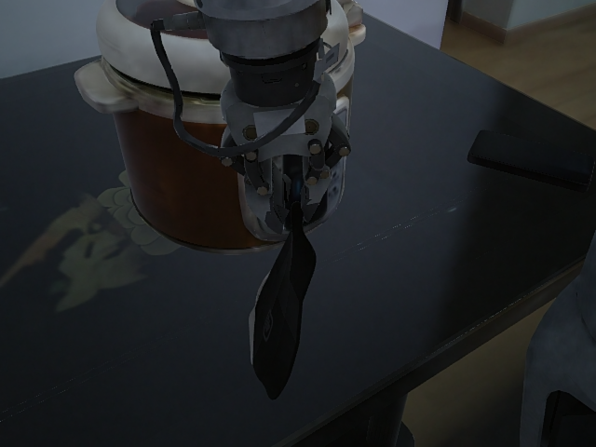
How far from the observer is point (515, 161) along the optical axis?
79.9cm

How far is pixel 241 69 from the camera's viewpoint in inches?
13.28

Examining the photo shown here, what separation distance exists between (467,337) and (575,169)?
33.4 centimetres

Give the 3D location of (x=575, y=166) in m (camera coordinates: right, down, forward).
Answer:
(0.393, -0.081, 0.792)

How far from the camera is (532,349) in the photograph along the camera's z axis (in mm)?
420

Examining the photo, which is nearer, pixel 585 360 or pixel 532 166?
pixel 585 360

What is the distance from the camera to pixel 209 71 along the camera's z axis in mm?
498

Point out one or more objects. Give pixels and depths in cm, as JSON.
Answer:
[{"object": "black phone", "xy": [519, 164], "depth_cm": 79.4}, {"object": "thin black sheet", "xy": [283, 311], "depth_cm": 47.1}]

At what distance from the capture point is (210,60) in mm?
496

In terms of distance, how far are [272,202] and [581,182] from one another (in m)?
0.54

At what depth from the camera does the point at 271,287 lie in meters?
0.53

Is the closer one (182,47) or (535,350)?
(535,350)

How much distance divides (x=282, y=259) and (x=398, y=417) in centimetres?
69.8

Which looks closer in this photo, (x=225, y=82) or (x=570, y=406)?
(x=570, y=406)

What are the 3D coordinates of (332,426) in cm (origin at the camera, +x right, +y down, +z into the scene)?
(3.4, 19.5, 53.9)

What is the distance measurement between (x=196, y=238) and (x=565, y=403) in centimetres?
39.9

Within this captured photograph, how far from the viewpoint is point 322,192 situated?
1.406 ft

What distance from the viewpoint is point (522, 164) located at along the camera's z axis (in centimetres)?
79.4
